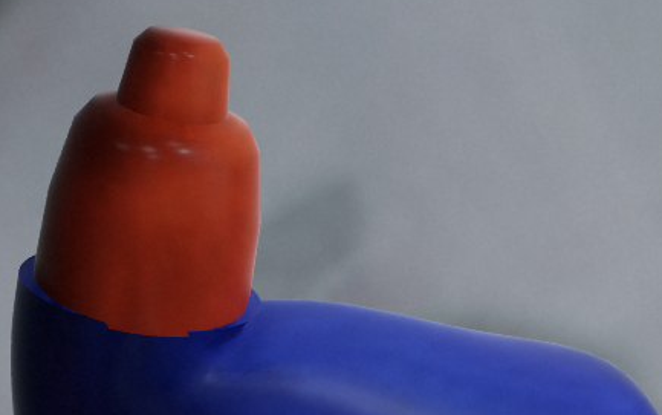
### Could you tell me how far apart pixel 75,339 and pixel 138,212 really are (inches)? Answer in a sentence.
It's about 0.8 in.

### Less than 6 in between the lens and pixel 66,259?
Nope.

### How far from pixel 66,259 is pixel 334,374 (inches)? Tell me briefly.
Somewhere around 1.7 in.

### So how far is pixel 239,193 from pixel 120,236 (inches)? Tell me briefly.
roughly 0.7 in

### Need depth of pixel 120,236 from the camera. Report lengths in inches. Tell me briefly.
Maybe 8.3 in.

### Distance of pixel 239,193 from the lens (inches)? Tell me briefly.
Depth: 8.5 in.

